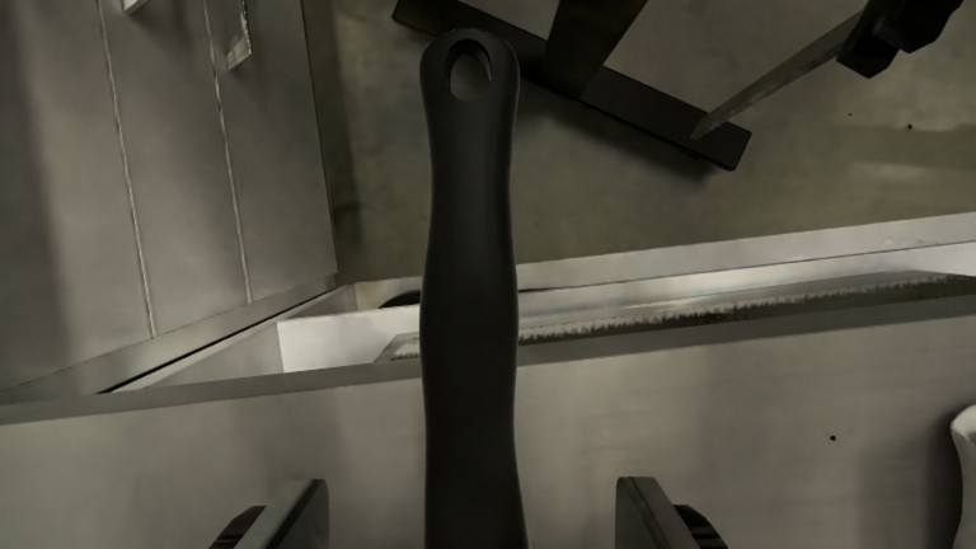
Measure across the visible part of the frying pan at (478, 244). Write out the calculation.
Real size ~ 2.4 cm
Edge pixels: (420, 289), (518, 288)
Apparent size = sqrt((518 - 420)**2 + (289 - 288)**2) = 98 px
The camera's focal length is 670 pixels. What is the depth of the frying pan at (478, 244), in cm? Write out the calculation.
Depth = focal length * real size / apparent size = 670 * 2.4 / 98 = 16.4 cm
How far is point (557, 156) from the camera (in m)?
1.159
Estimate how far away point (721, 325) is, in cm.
28.2
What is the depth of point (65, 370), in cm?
39.0
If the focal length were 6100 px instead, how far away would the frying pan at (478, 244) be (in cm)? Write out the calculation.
Depth = focal length * real size / apparent size = 6100 * 2.4 / 98 = 149.4 cm
